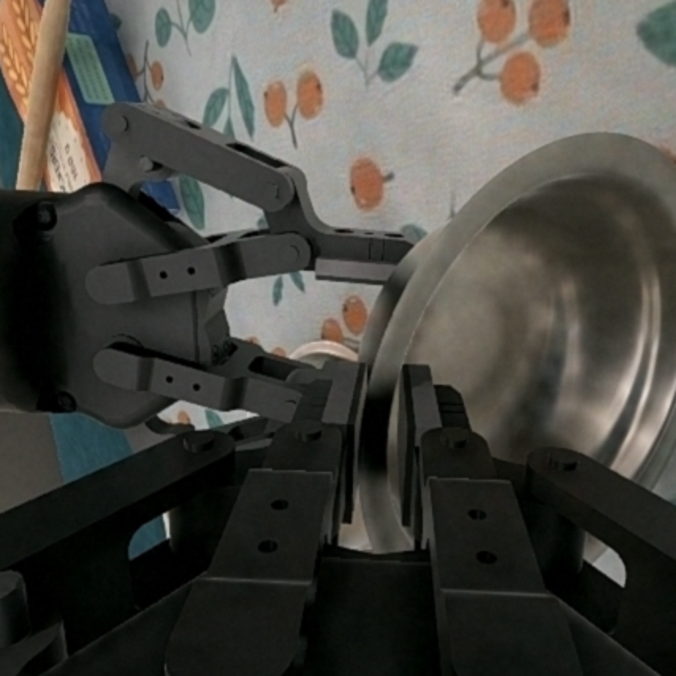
From the camera, how far is the wooden stick at (48, 65)? Measure in cm.
Answer:
about 43.3cm
What's the depth of the point at (350, 320) in this frame? Measure in cm.
Answer:
about 35.4cm
Tell me the distance from the camera to the point at (466, 254). Measure in cm.
Answer:
about 19.6cm
Please identify which of the point at (418, 634) and the point at (578, 255) is nearest the camera.
Answer:
the point at (418, 634)
